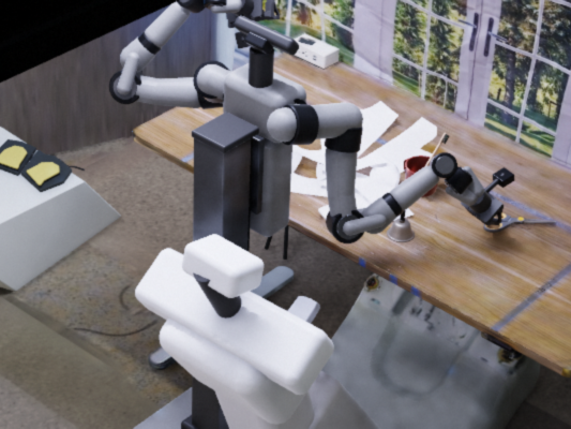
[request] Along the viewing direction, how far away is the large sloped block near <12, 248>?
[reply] roughly 509 cm
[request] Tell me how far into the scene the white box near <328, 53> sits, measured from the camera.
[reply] roughly 472 cm
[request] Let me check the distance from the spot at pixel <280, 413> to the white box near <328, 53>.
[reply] roughly 131 cm
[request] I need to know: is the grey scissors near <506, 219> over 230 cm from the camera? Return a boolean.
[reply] true
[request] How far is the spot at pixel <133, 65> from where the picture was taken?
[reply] roughly 398 cm
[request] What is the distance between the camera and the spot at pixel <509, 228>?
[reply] roughly 408 cm
